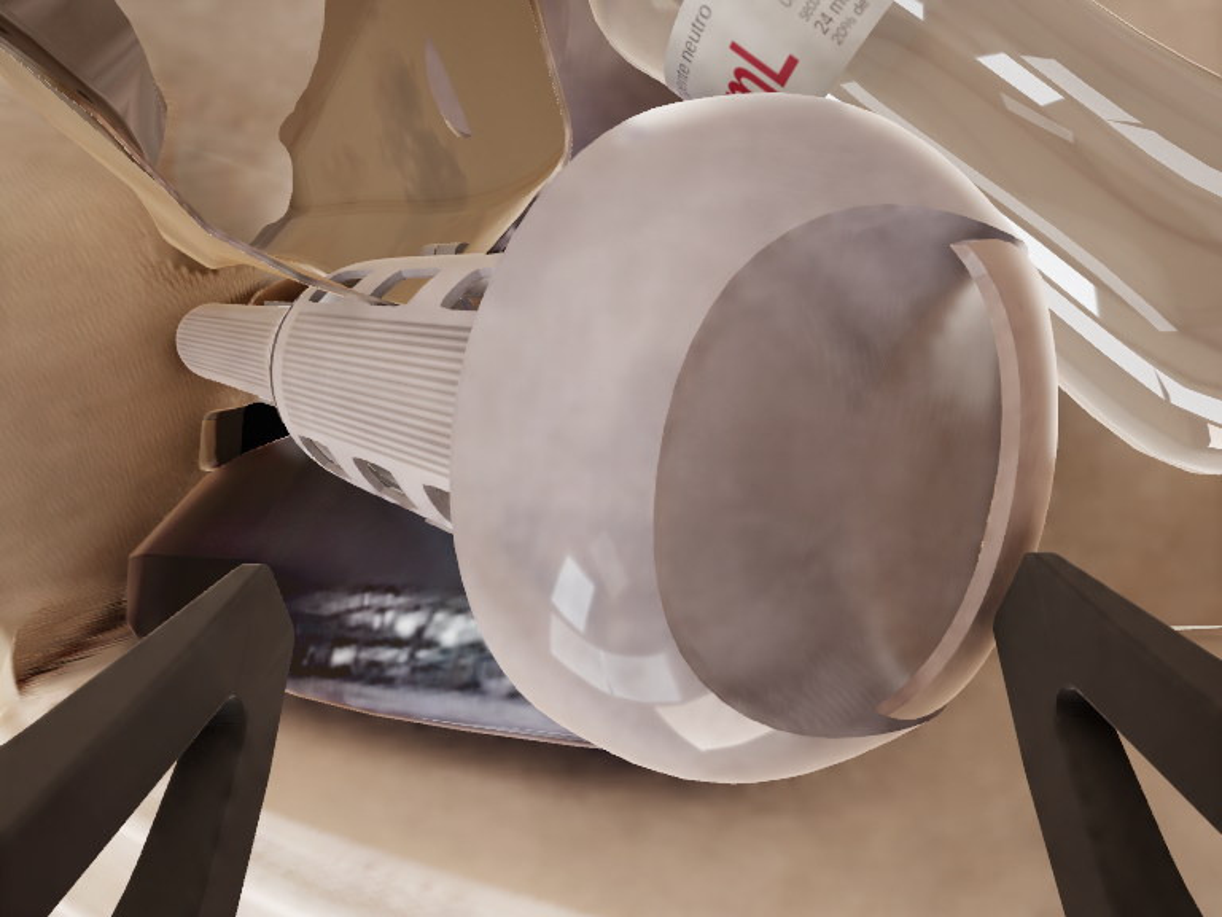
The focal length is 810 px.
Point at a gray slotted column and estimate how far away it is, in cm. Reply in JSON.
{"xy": [672, 425], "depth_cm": 8.9}
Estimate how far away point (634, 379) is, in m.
0.087
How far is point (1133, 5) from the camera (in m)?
0.197
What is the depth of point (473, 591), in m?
0.106
